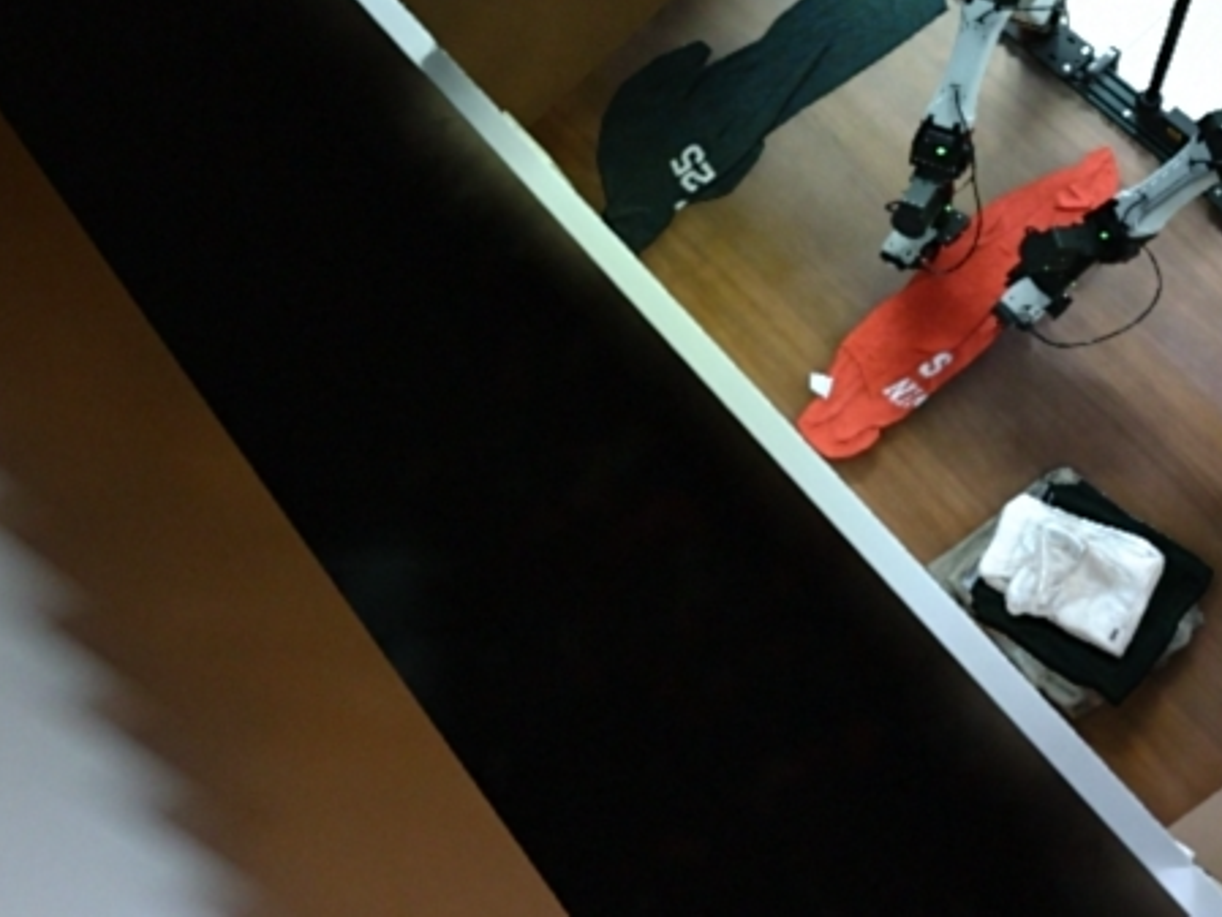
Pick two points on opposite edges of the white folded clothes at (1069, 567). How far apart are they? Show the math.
Actual span ≈ 16.2 cm
Endpoints: (1049, 619), (1088, 522)
Span in pixels = sqrt((1088 - 1049)^2 + (619 - 522)^2) = 105 px
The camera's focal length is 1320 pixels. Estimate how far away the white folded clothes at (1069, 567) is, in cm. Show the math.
Distance from the camera = focal length * actual span / span in pixels = 1320 * 16.2 / 105 = 203.7 cm
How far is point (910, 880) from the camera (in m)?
2.711
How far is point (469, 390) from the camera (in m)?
3.259
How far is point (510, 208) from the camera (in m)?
3.332
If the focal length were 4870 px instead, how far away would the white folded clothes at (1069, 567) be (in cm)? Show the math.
Distance from the camera = focal length * actual span / span in pixels = 4870 * 16.2 / 105 = 751.4 cm
